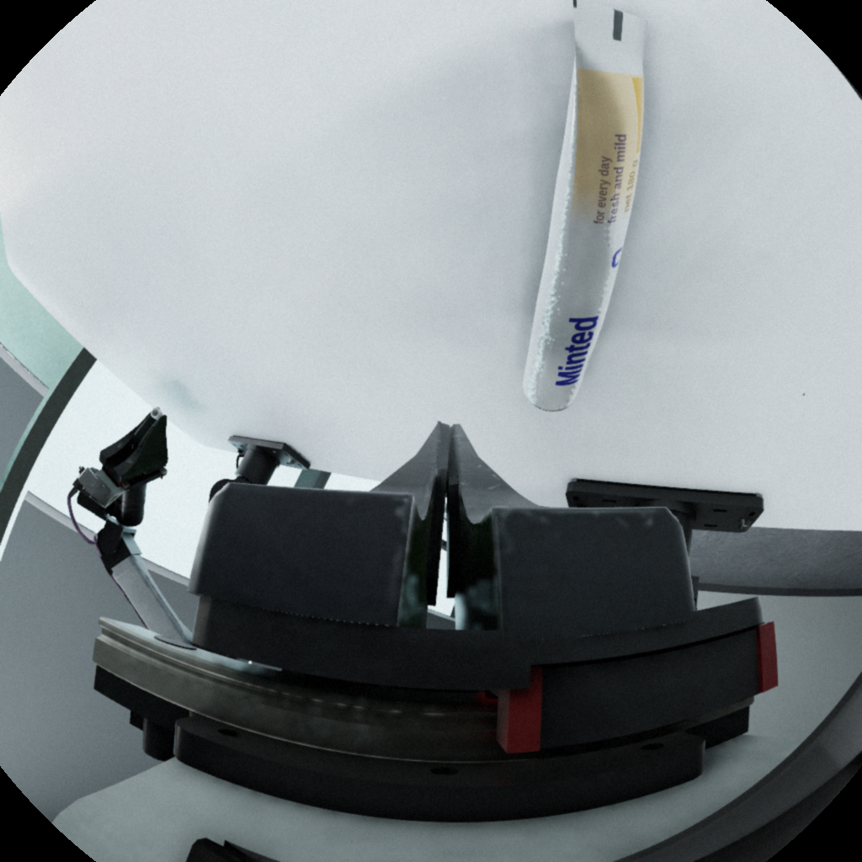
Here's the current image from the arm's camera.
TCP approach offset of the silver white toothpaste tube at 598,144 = 3.7 cm.
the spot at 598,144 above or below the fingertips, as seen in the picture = Above.
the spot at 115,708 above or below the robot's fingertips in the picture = Below.
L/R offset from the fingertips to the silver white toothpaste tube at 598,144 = Right by 4.1 cm.
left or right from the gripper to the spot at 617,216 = Right.
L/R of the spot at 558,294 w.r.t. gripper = Right.
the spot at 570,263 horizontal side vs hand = Right.
